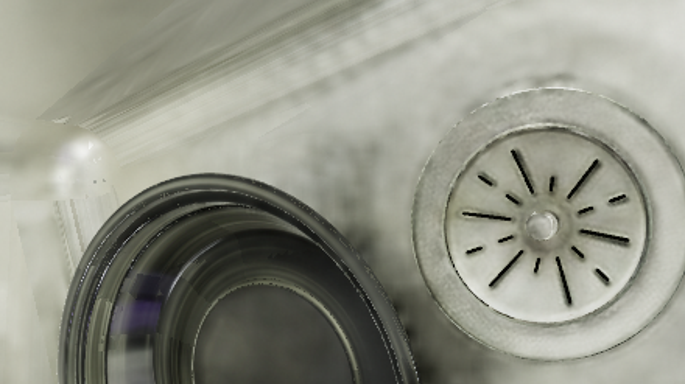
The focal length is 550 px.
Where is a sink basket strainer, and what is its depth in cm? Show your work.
Pixel: (555, 195)
Opposite edges: (443, 225), (648, 225)
Apparent size = 648 - 443 = 205 px
True size ≈ 8.5 cm
Distance = focal length · true size / apparent size = 550 · 8.5 / 205 = 22.8 cm
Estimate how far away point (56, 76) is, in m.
0.25
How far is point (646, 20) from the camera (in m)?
0.21
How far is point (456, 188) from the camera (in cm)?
25.2
